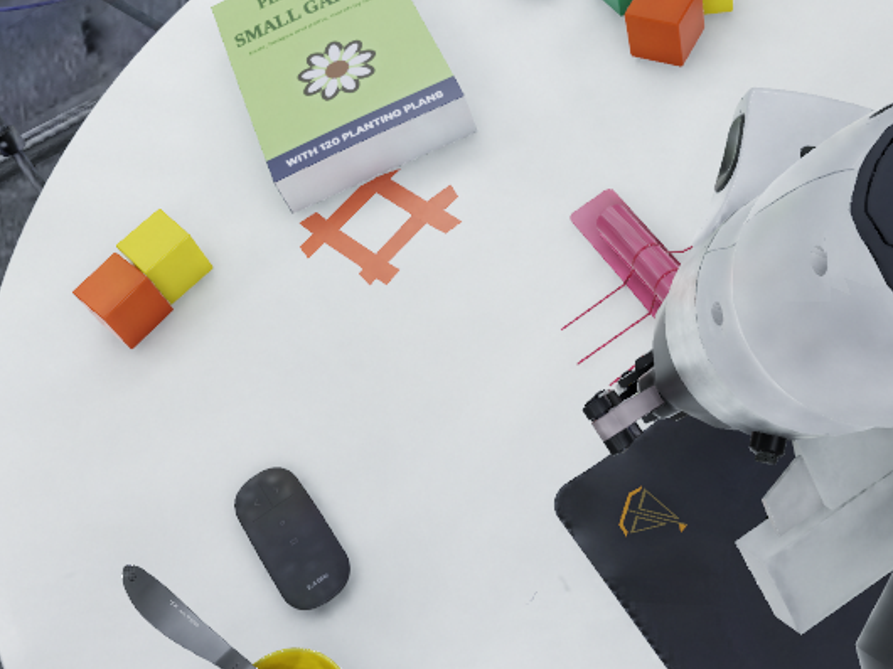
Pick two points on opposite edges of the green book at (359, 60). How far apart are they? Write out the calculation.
Physical size ≈ 17.6 cm
Opposite edges: (247, 110), (428, 30)
Size in the image = sqrt((428 - 247)^2 + (110 - 30)^2) = 198 px
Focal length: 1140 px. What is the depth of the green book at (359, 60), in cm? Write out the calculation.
Distance = focal length * physical size / size in the image = 1140 * 17.6 / 198 = 101.3 cm
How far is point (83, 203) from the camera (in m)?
1.071
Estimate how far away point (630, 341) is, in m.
0.849
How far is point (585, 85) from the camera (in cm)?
99.6
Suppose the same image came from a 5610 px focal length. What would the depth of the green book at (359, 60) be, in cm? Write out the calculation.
Distance = focal length * physical size / size in the image = 5610 * 17.6 / 198 = 498.7 cm
